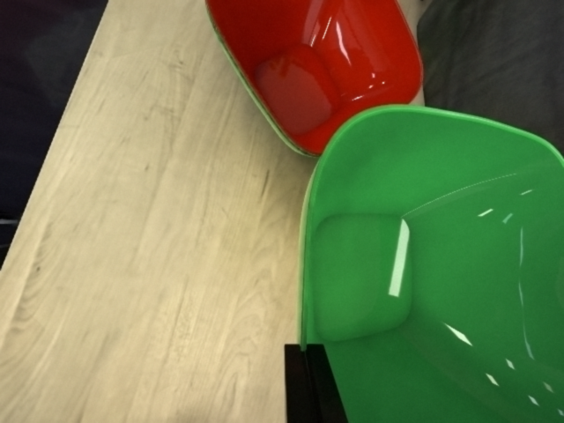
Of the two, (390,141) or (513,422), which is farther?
(513,422)

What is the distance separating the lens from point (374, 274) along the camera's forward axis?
17.2 cm

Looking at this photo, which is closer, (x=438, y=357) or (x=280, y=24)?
(x=438, y=357)

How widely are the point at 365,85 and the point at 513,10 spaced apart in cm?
16.7

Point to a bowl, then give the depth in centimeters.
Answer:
(229, 55), 16.6 centimeters

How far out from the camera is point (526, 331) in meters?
0.139

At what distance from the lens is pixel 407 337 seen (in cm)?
17.1

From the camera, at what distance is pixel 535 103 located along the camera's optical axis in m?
0.216

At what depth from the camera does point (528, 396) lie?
132 mm

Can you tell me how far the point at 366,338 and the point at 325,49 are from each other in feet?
1.140

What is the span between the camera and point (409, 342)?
0.168 meters

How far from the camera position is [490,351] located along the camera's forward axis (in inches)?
5.90

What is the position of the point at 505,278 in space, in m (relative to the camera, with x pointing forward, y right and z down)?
(0.148, 0.172, 0.052)

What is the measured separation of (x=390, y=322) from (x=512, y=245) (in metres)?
0.110

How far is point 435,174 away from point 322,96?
0.652ft

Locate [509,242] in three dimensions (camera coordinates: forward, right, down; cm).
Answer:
(14.6, 17.3, 2.4)

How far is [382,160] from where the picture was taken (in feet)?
0.380

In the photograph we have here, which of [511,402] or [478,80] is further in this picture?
[478,80]
